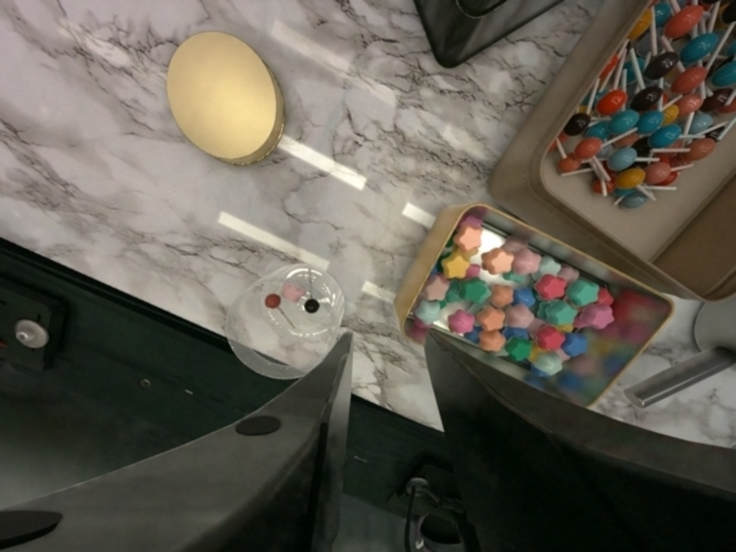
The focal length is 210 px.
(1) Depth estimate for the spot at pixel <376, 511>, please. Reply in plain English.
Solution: Approximately 290mm.
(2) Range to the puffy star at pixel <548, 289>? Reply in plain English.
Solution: It's about 182mm away.
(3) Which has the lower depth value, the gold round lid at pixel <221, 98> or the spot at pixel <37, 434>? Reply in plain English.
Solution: Closer: the gold round lid at pixel <221, 98>
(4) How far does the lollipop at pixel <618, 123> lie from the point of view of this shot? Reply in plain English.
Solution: Somewhere near 154mm.
